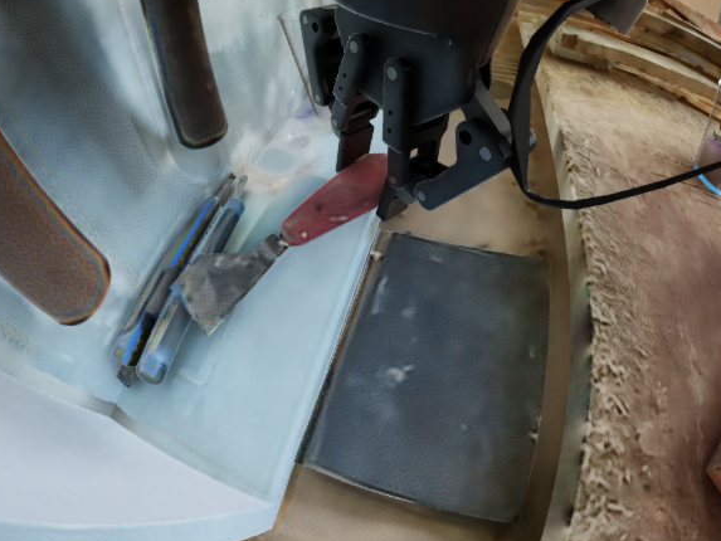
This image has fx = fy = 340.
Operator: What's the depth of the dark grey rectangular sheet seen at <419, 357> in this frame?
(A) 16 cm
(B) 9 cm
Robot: (A)
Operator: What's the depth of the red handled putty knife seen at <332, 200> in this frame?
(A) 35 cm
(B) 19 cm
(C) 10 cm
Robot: (B)
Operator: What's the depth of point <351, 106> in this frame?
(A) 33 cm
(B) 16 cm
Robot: (B)
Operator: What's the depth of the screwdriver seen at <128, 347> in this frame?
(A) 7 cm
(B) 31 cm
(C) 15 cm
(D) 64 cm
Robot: (C)
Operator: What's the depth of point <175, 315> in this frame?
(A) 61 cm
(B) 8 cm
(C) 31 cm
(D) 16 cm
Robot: (D)
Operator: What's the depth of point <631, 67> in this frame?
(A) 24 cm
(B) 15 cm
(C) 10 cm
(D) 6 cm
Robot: (A)
